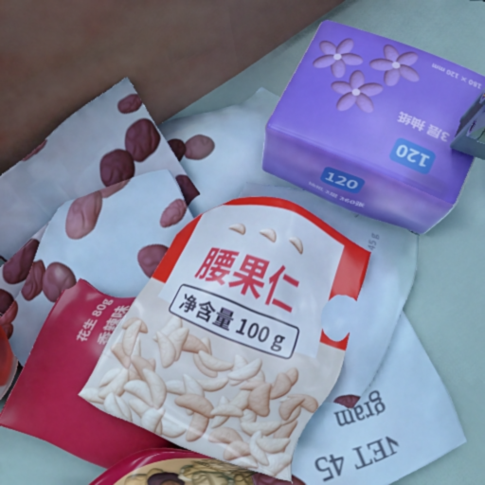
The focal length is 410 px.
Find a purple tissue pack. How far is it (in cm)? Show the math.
Position in the image: (350, 153)
Edges: (284, 89), (472, 165)
Size in pixels = √((472 - 284)² + (165 - 89)²) = 203 px
Real size ≈ 12.9 cm
Distance = focal length × real size / size in pixels = 410 × 12.9 / 203 = 26.1 cm
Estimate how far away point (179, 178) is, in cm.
32.6
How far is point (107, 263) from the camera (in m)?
0.297
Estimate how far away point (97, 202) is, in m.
0.306
